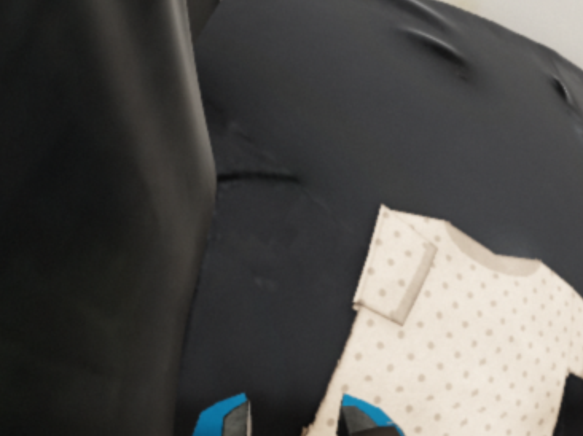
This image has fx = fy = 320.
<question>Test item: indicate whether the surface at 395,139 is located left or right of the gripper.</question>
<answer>right</answer>
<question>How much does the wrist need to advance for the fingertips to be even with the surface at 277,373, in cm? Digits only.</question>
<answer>12.3</answer>
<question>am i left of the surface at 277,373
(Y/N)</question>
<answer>N</answer>
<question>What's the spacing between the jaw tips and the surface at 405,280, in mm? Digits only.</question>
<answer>207</answer>
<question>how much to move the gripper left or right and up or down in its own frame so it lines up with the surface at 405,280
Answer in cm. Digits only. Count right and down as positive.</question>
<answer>(12.3, -3.6)</answer>
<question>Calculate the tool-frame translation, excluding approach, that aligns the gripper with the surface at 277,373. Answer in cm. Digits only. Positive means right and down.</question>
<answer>(-1.2, 4.5)</answer>
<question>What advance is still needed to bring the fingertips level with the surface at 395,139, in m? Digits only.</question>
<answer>0.265</answer>
